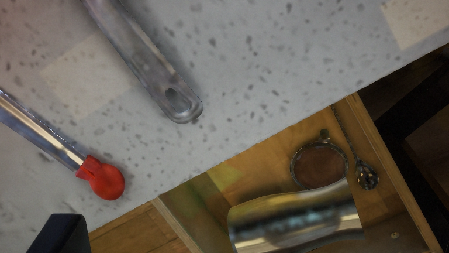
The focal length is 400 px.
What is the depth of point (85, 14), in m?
0.180
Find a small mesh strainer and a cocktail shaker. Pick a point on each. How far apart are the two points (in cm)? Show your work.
Small mesh strainer: pixel (332, 164), depth ~ 51.6 cm
Cocktail shaker: pixel (335, 214), depth ~ 48.1 cm
Difference across the image ~ 5.7 cm
Depth difference = 51.6 - 48.1 = 3.5 cm
Distance = sqrt(difference across the image**2 + depth difference**2) = sqrt(5.7**2 + 3.5**2) = 6.7 cm
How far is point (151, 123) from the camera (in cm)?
19.8
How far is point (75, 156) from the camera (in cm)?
20.5
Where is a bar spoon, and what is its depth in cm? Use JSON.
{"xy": [369, 179], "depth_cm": 53.3}
